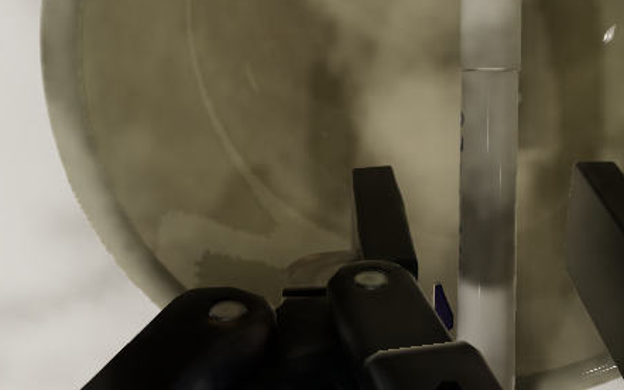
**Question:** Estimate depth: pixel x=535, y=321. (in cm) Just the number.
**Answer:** 18.6

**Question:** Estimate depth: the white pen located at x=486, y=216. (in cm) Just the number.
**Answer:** 16.6

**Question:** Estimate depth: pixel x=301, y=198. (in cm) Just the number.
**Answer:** 20.0

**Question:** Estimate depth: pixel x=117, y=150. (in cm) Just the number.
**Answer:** 15.8

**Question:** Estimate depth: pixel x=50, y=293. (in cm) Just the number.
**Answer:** 24.1

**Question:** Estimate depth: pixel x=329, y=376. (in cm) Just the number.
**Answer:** 12.2

